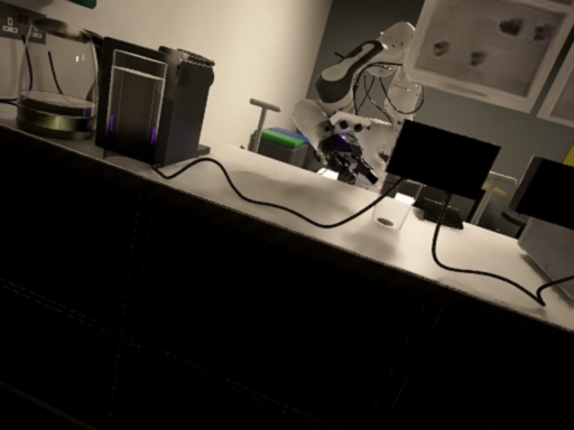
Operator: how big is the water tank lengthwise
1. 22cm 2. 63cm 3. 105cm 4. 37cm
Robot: 1
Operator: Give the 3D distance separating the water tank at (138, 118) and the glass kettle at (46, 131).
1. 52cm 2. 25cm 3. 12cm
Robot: 2
